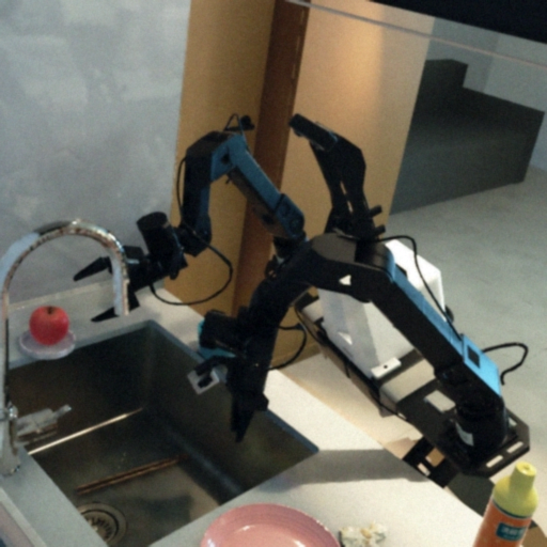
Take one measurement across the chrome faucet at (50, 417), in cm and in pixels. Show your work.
Real size ≈ 3.7 cm
Opposite edges: (48, 409), (56, 432)
Size in the image = √((56 - 48)² + (432 - 409)²) = 24 px
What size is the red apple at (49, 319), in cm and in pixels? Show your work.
Real size ≈ 7.6 cm
Opposite edges: (49, 305), (49, 345)
Size in the image = 345 - 305 = 40 px
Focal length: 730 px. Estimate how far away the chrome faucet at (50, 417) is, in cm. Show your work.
Depth = focal length × real size / size in the image = 730 × 3.7 / 24 = 112.5 cm
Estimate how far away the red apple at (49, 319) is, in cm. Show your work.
Depth = focal length × real size / size in the image = 730 × 7.6 / 40 = 138.7 cm
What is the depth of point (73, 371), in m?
1.44
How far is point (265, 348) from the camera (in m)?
1.21
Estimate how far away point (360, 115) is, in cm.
263.2
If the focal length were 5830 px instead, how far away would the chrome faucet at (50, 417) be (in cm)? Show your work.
Depth = focal length × real size / size in the image = 5830 × 3.7 / 24 = 898.8 cm
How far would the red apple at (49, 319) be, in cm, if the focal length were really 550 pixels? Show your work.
Depth = focal length × real size / size in the image = 550 × 7.6 / 40 = 104.5 cm
